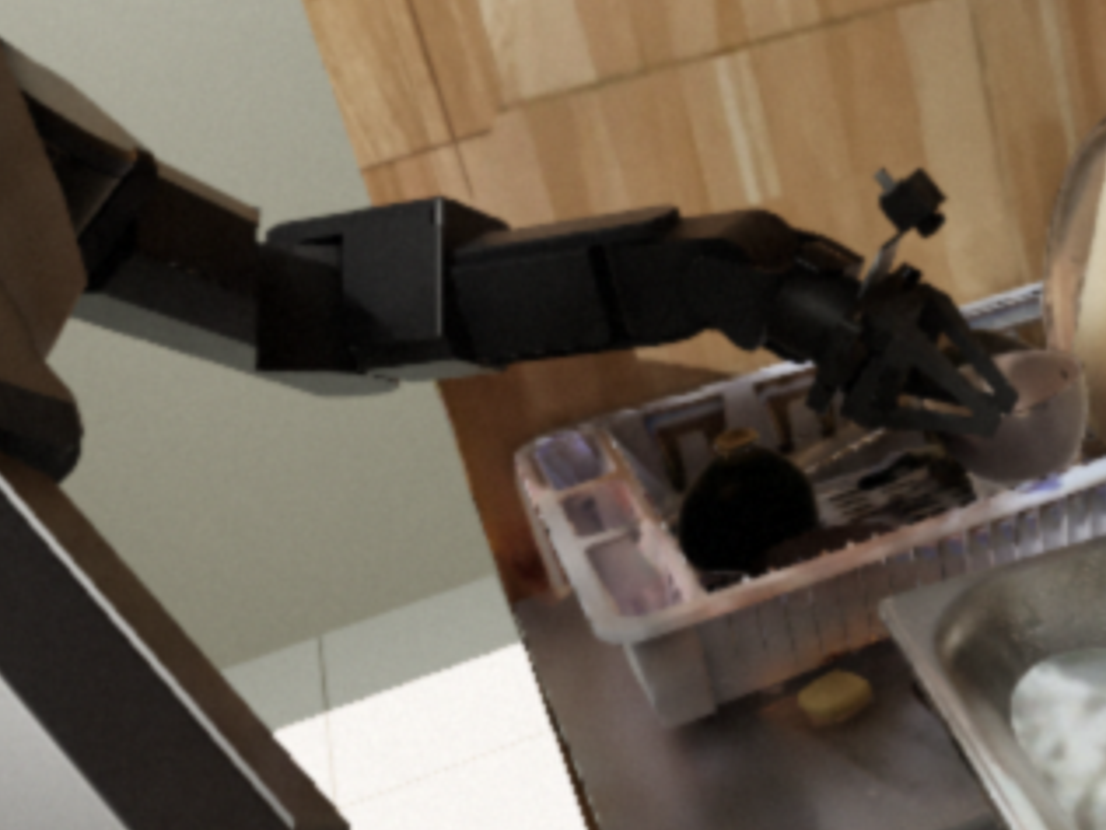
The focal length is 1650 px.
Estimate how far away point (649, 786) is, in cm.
103.2
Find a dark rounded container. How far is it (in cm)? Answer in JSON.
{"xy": [782, 499], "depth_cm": 122.5}
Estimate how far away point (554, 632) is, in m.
1.278
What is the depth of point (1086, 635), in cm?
90.2
